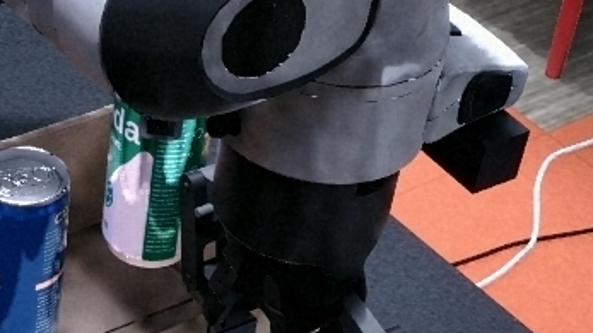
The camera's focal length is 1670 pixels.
* **Distance (the surface at (489, 233), the blue can at (28, 175)) (mm):** 1453
* **the surface at (489, 233)/the blue can at (28, 175) closer to camera:** blue can at (28, 175)
* **the surface at (469, 65) distance from viewpoint (mm):** 659
* **the surface at (149, 120) depth value (mm):** 833
